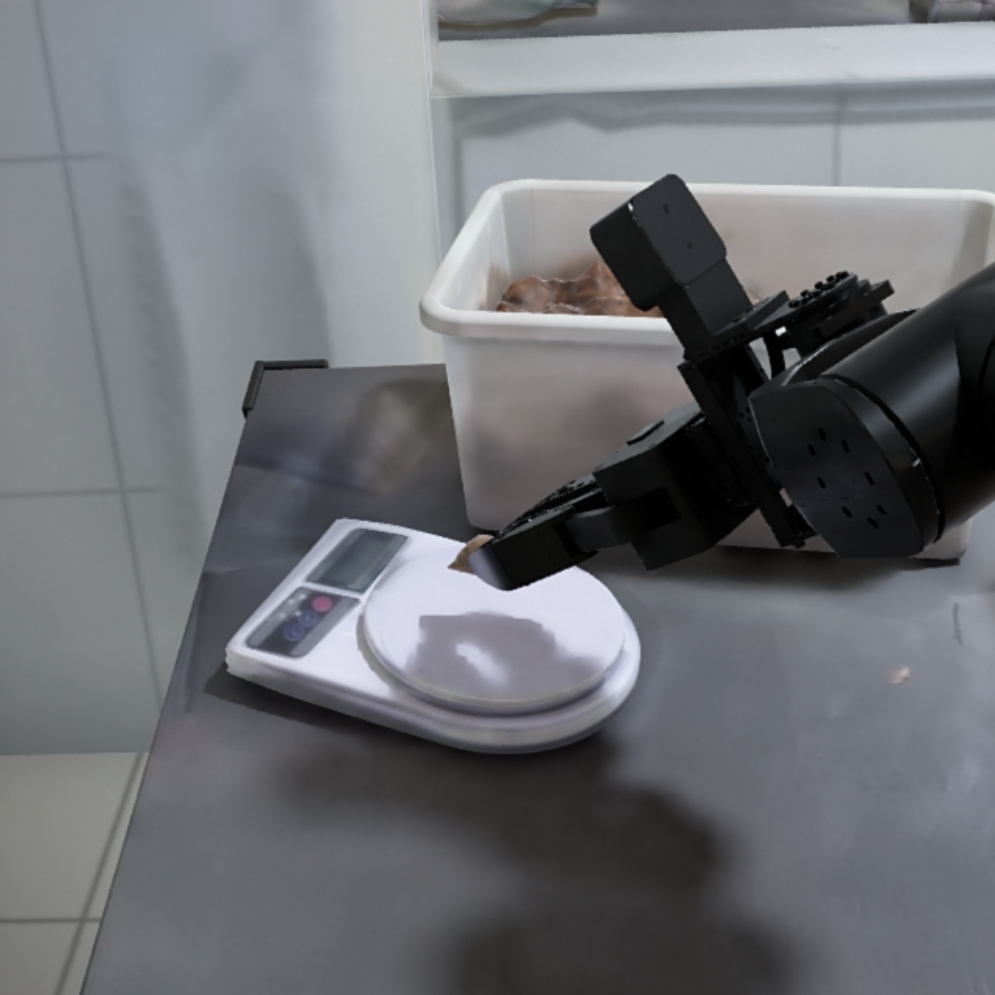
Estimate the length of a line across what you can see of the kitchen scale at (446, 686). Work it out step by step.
Actual size ≈ 22.1 cm
Edge pixels: (264, 600), (635, 684)
Size in pixels = √((635 - 264)² + (684 - 600)²) = 380 px
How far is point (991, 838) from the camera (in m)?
0.883
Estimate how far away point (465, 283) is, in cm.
113.1
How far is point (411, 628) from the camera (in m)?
0.999
